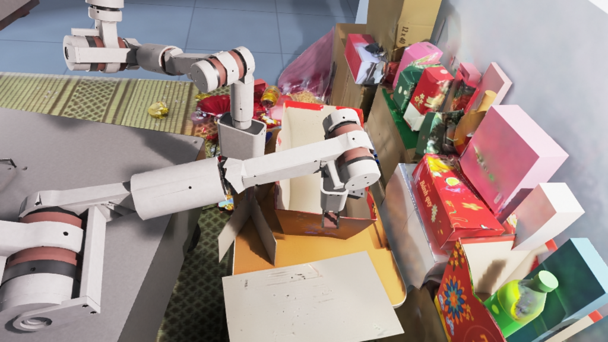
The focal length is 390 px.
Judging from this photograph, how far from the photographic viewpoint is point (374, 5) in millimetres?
1378

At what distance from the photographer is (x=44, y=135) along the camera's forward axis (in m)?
0.935

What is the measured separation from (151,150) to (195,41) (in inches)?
52.64

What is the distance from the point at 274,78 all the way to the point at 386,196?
110.6 cm

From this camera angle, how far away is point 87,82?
1729 millimetres

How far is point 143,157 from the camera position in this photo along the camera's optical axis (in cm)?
92.0

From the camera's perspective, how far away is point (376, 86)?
1.373m

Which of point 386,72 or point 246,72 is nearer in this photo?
point 246,72

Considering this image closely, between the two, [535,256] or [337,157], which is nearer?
[337,157]

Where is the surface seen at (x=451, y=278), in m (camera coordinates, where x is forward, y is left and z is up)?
(0.744, -0.280, -0.204)

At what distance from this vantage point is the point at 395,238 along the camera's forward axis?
968 millimetres

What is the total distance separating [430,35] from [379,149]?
0.387 m

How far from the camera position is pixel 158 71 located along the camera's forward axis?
727 mm

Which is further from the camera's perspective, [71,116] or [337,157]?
[71,116]

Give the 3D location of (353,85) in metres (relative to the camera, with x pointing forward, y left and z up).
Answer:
(1.450, -0.183, 0.317)

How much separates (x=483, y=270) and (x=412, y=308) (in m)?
0.184

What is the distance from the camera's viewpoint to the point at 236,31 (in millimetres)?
2215
